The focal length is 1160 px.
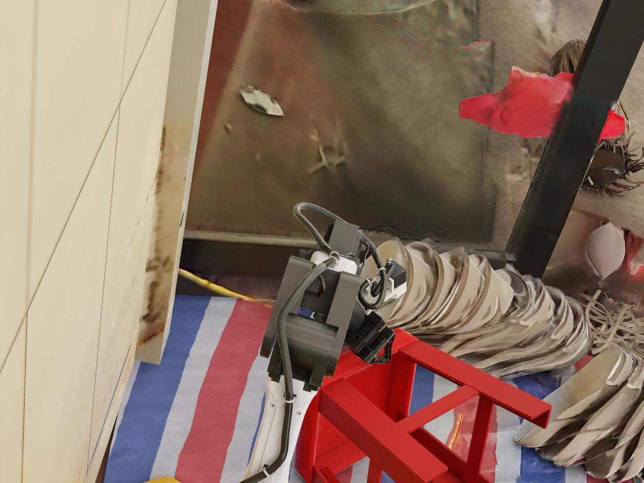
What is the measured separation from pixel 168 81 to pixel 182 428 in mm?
598

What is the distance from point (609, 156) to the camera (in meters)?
2.545

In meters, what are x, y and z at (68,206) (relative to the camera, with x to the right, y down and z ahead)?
(-0.235, -0.033, 1.082)

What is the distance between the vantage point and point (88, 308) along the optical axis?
1.344 m

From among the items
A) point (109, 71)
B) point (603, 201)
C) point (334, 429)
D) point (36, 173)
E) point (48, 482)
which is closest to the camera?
point (36, 173)

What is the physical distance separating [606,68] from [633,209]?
0.791 meters

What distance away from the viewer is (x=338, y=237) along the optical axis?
1673mm

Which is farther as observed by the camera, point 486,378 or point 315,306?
point 486,378

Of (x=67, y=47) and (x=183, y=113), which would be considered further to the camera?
(x=183, y=113)

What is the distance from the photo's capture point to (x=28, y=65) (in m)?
0.817

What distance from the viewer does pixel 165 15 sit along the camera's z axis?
1.443 metres

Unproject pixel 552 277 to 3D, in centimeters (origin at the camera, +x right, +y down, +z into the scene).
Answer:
(47.0, 7.3, 237.1)

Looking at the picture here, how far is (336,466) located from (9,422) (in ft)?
3.068

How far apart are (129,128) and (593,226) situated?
1.430 meters

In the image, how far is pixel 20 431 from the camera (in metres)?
1.088

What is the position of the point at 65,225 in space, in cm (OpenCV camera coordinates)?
(-24.0, -1.5, 108.9)

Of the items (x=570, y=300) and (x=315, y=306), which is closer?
(x=315, y=306)

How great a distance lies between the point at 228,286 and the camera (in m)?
2.108

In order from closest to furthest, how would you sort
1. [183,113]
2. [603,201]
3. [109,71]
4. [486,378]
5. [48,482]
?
1. [109,71]
2. [48,482]
3. [183,113]
4. [486,378]
5. [603,201]

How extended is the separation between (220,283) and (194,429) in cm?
30.7

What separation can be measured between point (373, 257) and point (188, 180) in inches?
12.03

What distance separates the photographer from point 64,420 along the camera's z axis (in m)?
1.344

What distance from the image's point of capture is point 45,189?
0.963 metres
